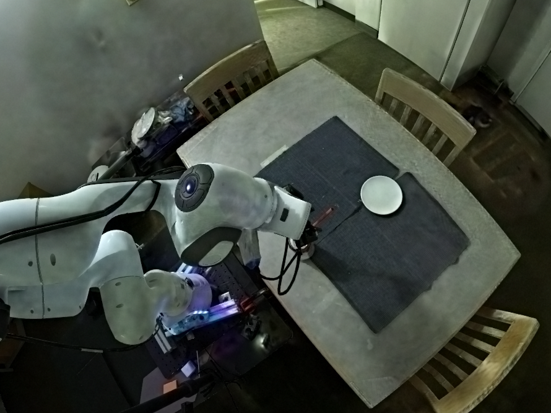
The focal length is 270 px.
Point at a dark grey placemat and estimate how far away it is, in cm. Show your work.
Location: (387, 256)
Opposite edges: (358, 212), (425, 290)
Size in pixels = sqrt((425 - 358)**2 + (290 - 212)**2) = 103 px
True size ~ 32.7 cm
Distance from the camera = focal length * true size / size in pixels = 270 * 32.7 / 103 = 85.7 cm
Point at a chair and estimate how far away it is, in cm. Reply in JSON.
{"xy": [506, 355], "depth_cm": 60.6}
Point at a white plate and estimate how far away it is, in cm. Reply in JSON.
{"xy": [388, 195], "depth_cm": 86.5}
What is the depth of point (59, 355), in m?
0.834
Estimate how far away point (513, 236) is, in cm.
151.9
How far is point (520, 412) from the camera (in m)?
1.201
